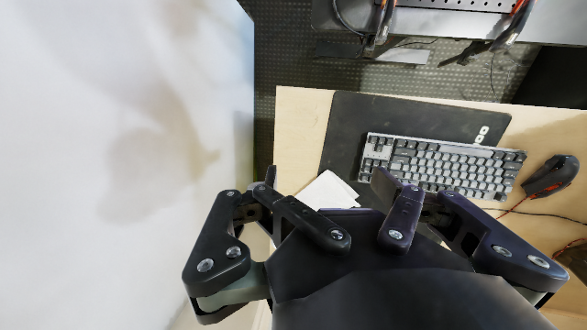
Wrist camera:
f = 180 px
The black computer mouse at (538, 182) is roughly 68 millimeters across.
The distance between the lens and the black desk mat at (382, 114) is 436 millimeters.
